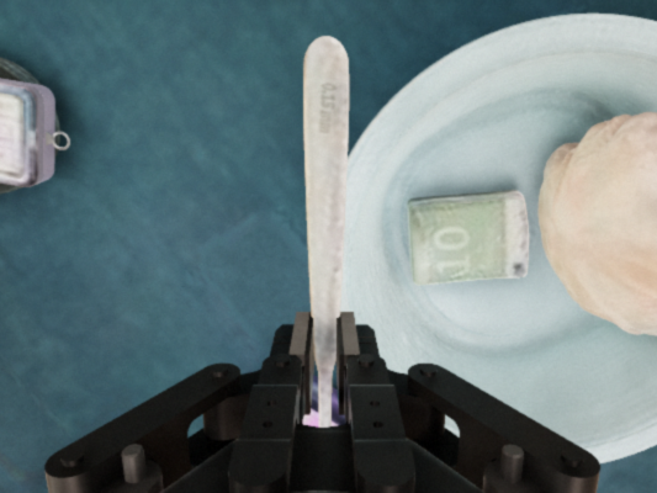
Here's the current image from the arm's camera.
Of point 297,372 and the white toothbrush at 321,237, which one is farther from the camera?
white toothbrush at 321,237

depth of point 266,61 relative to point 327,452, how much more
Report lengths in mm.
230

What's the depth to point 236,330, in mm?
427

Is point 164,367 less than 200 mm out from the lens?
No.

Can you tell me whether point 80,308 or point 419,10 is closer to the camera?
point 419,10

